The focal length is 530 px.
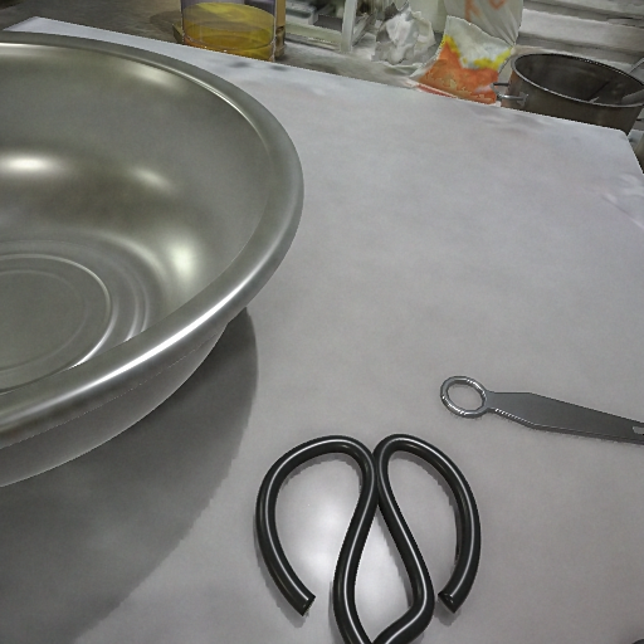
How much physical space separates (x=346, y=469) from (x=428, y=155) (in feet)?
1.248

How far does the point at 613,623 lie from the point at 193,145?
36.0 centimetres

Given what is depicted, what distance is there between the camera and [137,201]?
396 mm

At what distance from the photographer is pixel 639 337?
1.240 feet

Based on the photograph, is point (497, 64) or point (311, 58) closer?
point (497, 64)

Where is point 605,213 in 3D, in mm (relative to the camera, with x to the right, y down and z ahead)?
(269, -103, 500)

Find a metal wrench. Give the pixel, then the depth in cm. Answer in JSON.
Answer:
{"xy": [562, 415], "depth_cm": 31.4}

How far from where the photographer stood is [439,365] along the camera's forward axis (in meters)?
0.338

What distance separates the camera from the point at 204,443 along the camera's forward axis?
0.280 meters

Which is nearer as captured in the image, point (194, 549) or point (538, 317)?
point (194, 549)

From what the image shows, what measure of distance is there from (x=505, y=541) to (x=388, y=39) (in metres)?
2.175

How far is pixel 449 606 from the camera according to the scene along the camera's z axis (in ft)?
0.745

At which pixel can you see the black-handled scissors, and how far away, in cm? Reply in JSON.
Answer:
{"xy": [347, 628], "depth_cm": 21.4}

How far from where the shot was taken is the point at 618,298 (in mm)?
408

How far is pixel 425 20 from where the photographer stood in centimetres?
206.2

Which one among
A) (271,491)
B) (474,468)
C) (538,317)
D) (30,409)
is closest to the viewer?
(30,409)

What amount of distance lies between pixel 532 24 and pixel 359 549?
6.293 ft

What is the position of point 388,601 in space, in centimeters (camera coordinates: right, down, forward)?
(2.9, 12.4, 23.4)

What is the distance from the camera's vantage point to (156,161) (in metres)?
0.387
